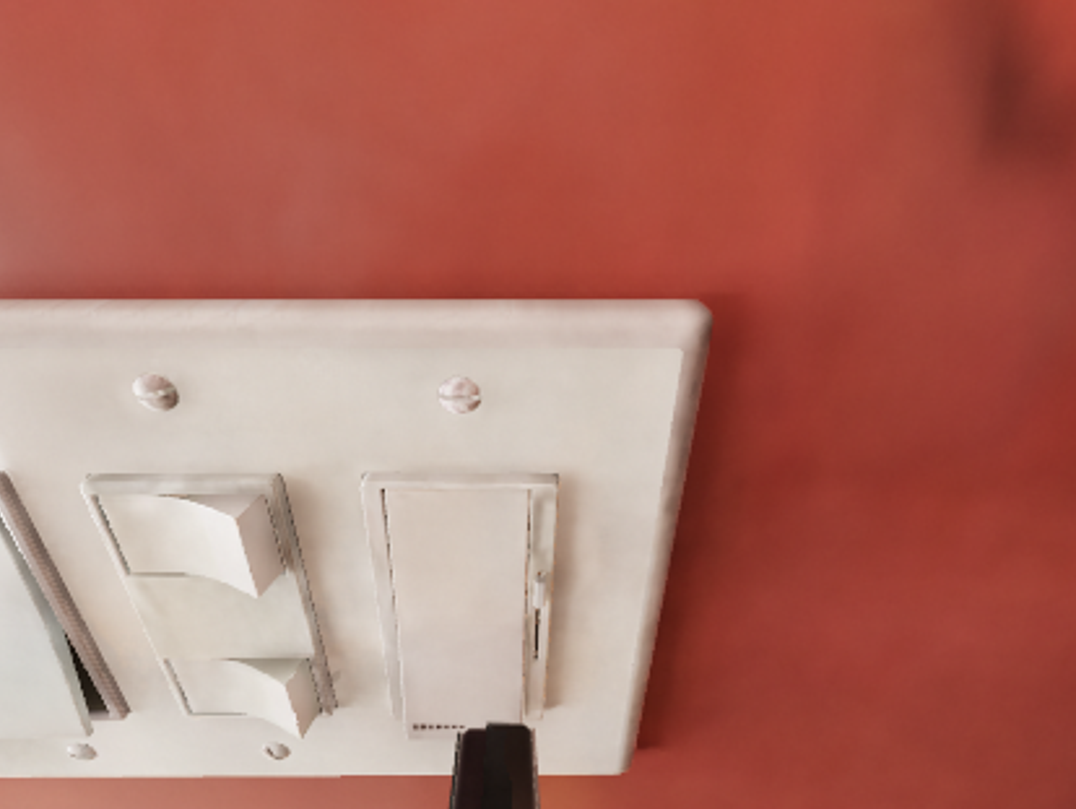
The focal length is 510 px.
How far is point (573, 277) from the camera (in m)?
0.08
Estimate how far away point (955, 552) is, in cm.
10.2
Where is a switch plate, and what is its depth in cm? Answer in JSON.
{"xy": [68, 438], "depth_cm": 8.2}
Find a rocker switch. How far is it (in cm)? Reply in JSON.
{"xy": [6, 615], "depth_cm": 9.4}
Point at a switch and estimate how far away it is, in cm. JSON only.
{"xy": [201, 537], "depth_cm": 8.6}
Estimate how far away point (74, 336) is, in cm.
7.4
